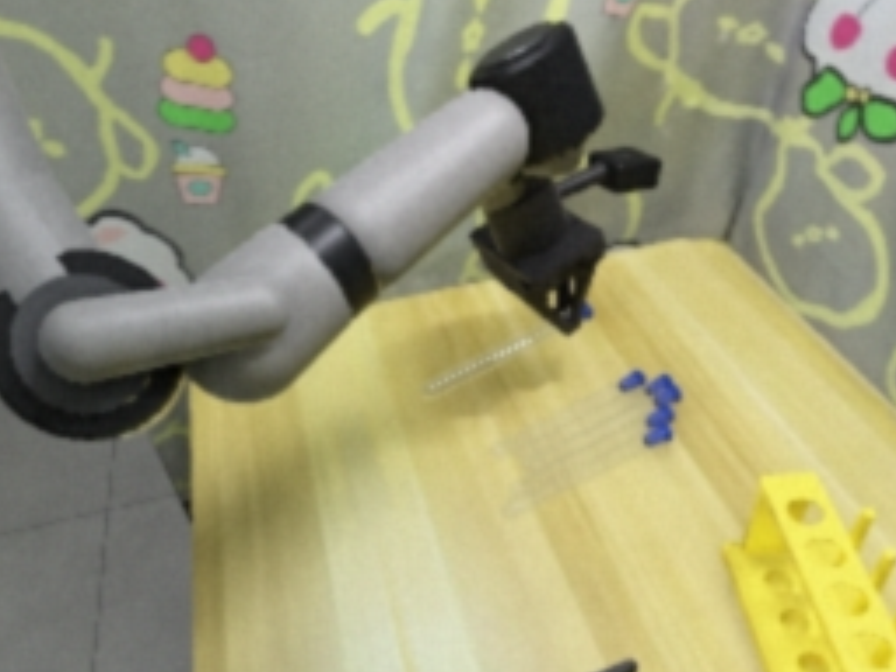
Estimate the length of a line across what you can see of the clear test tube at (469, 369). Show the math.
True span ≈ 12.9 cm
Opposite edges: (421, 395), (556, 325)
Apparent span = √((556 - 421)² + (395 - 325)²) = 152 px
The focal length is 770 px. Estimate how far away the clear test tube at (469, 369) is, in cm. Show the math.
Distance = focal length · true span / apparent span = 770 · 12.9 / 152 = 65.3 cm
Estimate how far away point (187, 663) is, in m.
1.392
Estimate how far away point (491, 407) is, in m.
0.700
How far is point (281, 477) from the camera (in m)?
0.663
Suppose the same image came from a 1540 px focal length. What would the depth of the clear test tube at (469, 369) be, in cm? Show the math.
Distance = focal length · true span / apparent span = 1540 · 12.9 / 152 = 130.7 cm
